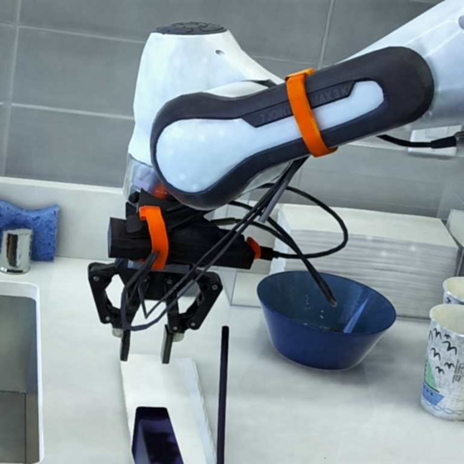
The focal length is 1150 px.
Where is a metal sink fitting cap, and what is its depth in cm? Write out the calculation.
Pixel: (13, 254)
Opposite edges: (13, 274), (17, 223)
Span in the image = √((17 - 13)² + (274 - 223)²) = 51 px
True span ≈ 6.8 cm
Distance from the camera = focal length · true span / span in the image = 1150 · 6.8 / 51 = 153.3 cm
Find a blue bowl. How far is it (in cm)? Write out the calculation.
Pixel: (365, 315)
Opposite edges: (261, 309), (384, 333)
Span in the image = √((384 - 261)² + (333 - 309)²) = 125 px
True span ≈ 14.9 cm
Distance from the camera = focal length · true span / span in the image = 1150 · 14.9 / 125 = 137.1 cm
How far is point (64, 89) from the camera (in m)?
1.511
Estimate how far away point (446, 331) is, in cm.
129.5
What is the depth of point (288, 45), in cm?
153.8
